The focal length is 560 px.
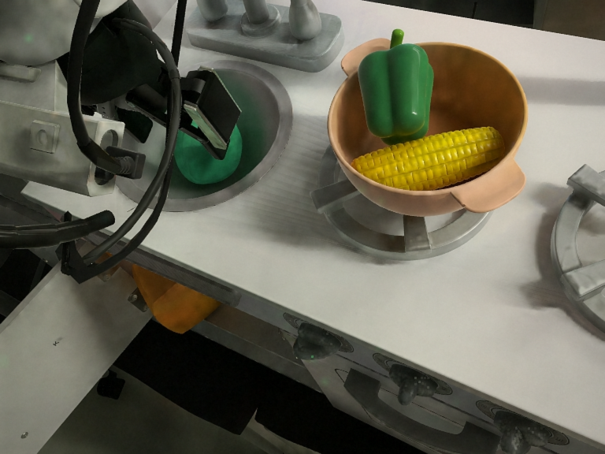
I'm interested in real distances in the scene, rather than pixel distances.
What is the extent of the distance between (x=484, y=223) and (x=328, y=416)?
1.540ft

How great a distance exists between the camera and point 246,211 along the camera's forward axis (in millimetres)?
428

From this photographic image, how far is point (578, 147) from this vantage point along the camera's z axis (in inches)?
15.68

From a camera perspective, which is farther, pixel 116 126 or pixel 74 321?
pixel 74 321

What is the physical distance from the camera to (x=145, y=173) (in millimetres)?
509

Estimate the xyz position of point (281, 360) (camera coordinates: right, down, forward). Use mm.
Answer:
(-28, 181, 756)

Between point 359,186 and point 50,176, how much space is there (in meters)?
0.172

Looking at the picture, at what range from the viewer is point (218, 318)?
0.683 m

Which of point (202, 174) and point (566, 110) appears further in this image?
point (202, 174)

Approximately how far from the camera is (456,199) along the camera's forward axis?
30.6 centimetres

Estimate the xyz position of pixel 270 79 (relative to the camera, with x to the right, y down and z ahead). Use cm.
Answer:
(-2.8, -13.0, 49.1)

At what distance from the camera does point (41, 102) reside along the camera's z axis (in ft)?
0.952

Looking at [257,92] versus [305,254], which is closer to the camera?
[305,254]

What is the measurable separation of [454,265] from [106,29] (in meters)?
0.259

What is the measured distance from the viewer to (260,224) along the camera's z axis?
420 mm

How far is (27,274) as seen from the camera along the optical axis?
1.202 meters

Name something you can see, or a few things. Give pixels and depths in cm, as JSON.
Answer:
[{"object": "green pepper", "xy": [381, 74], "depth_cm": 34.2}, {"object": "oven knob", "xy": [514, 439], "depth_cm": 34.5}, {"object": "tap knob", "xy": [307, 11], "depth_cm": 46.4}]

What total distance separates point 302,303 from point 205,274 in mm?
81
